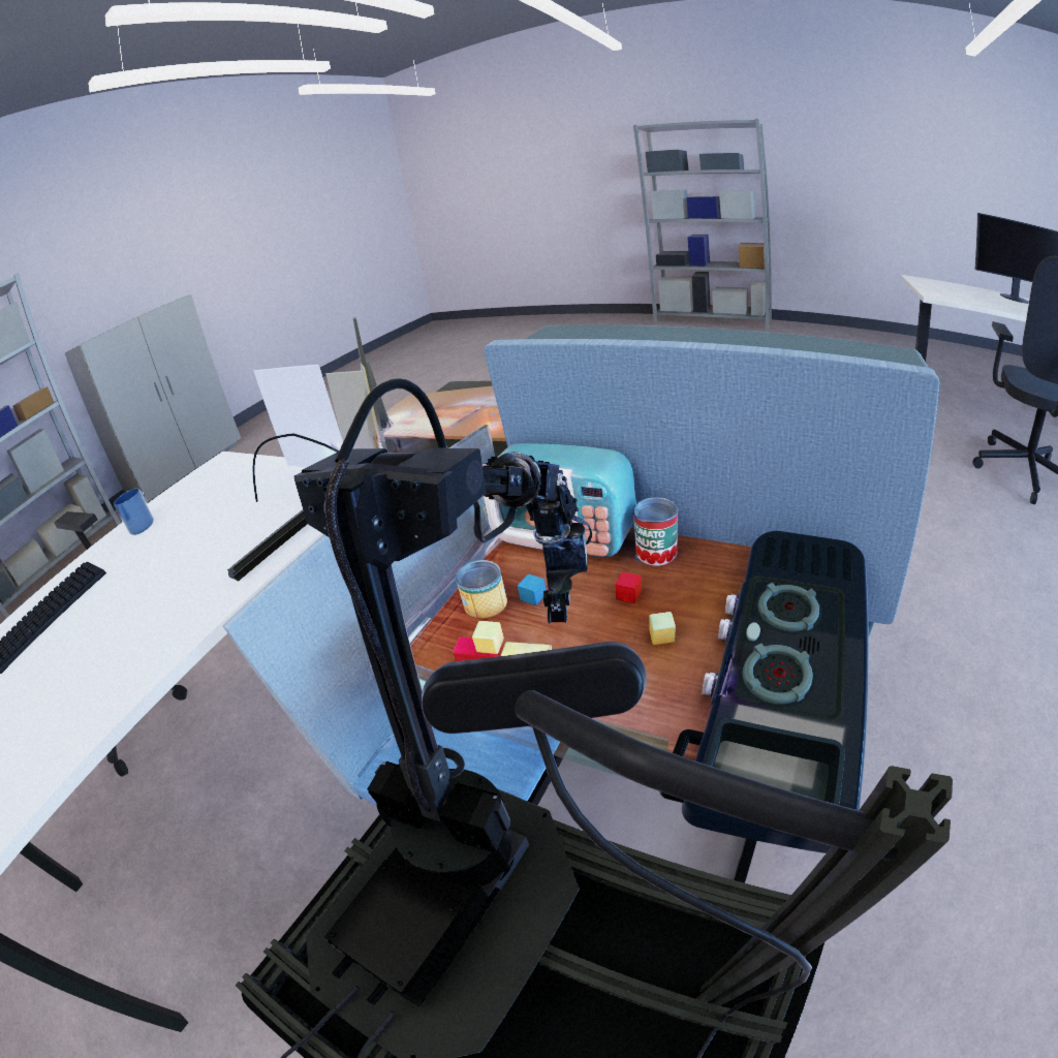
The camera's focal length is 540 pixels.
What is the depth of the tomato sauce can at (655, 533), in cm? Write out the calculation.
Real size ≈ 10.5 cm
Edge pixels: (655, 497), (655, 565)
Size in pixels = 565 - 497 = 68 px
Depth = focal length · real size / size in pixels = 540 · 10.5 / 68 = 83.4 cm
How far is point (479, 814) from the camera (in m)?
0.356
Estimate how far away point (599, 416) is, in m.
0.813
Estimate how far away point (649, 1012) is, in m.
0.341
